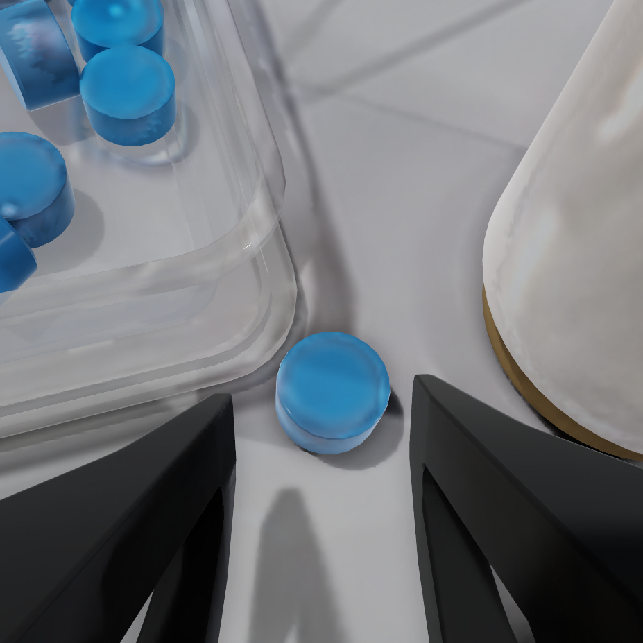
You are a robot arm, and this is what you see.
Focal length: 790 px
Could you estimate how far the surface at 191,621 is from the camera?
95 millimetres
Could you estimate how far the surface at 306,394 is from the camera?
134 millimetres
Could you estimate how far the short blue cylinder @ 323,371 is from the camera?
136 millimetres
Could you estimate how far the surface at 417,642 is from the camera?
131 millimetres
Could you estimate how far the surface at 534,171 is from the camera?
125 millimetres
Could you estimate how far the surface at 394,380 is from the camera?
150 millimetres
